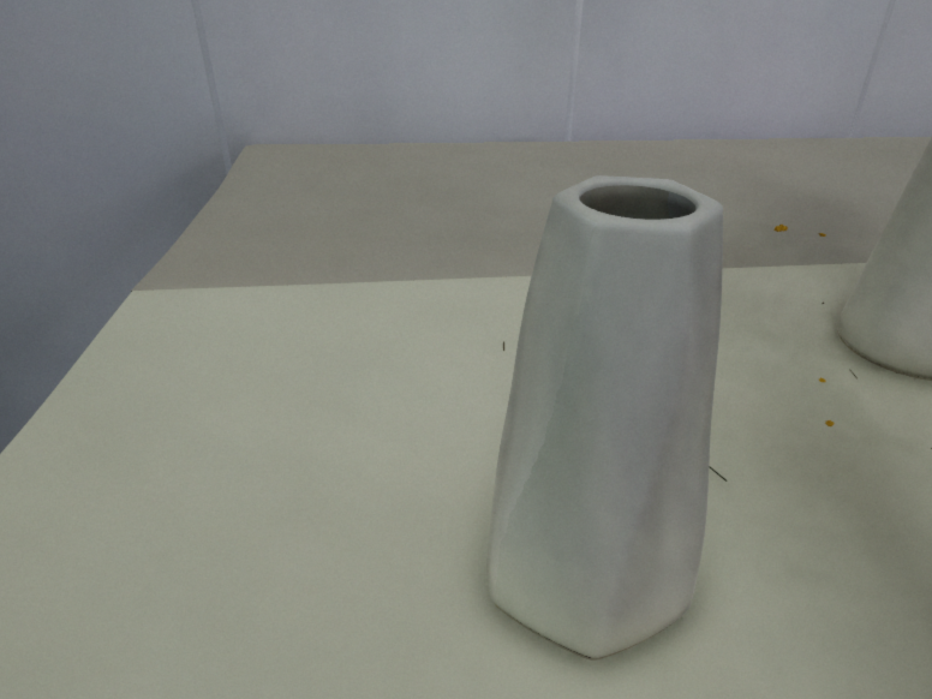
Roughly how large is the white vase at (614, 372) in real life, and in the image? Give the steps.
True span ≈ 15.0 cm
Endpoints: (583, 657), (636, 177)
Span in the image = √((636 - 583)² + (657 - 177)²) = 483 px
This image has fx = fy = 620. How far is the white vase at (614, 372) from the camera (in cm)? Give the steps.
Depth = focal length · true span / span in the image = 620 · 15.0 / 483 = 19.3 cm
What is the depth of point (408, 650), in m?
0.210
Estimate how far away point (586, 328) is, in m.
0.156
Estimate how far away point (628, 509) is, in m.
0.176
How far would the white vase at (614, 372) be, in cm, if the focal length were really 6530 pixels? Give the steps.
Depth = focal length · true span / span in the image = 6530 · 15.0 / 483 = 202.8 cm
